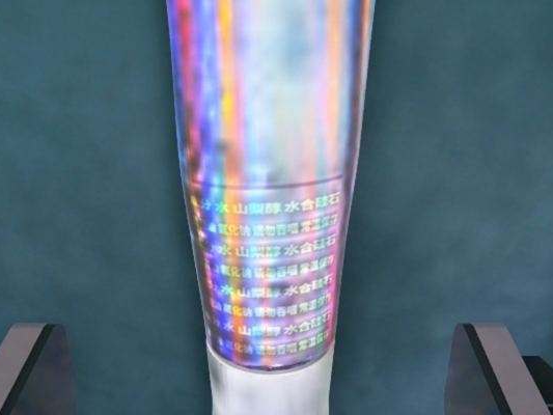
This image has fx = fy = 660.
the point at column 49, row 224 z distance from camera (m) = 0.180
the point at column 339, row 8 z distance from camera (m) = 0.134
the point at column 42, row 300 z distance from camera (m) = 0.191
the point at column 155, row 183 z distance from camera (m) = 0.174
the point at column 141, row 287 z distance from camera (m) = 0.189
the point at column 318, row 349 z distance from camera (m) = 0.164
